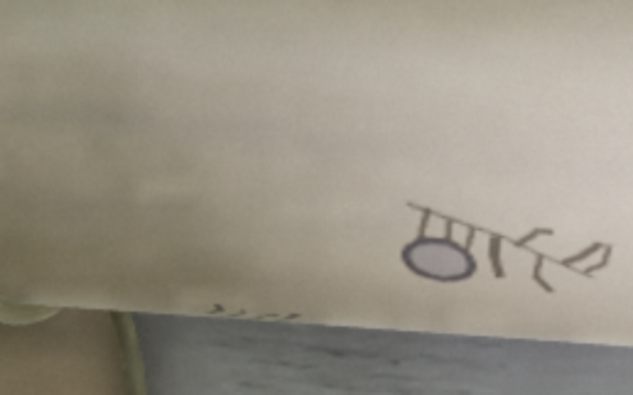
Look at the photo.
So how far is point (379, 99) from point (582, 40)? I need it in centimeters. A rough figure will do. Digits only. 2
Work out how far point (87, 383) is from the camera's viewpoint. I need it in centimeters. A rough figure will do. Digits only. 21
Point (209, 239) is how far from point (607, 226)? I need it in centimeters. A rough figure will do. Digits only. 4
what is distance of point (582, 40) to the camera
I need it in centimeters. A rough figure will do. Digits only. 15
